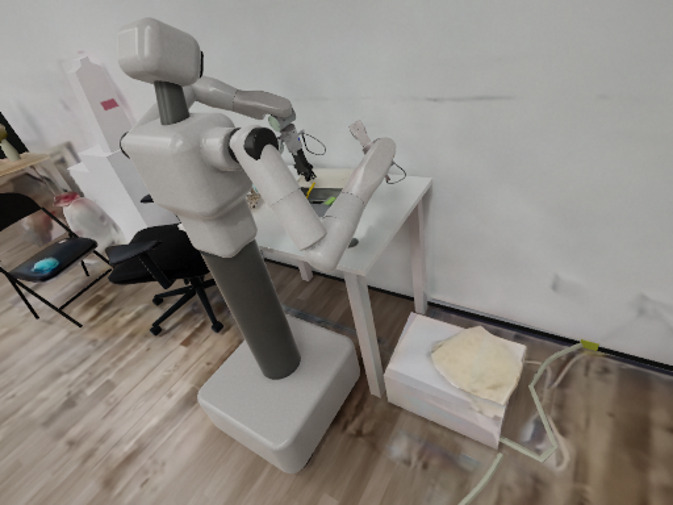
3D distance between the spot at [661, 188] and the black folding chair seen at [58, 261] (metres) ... 2.91
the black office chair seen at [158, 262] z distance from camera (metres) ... 1.95
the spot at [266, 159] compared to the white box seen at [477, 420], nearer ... spot at [266, 159]
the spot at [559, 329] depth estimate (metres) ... 1.61
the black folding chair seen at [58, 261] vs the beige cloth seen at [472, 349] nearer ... beige cloth
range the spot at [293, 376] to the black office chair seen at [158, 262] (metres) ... 1.03
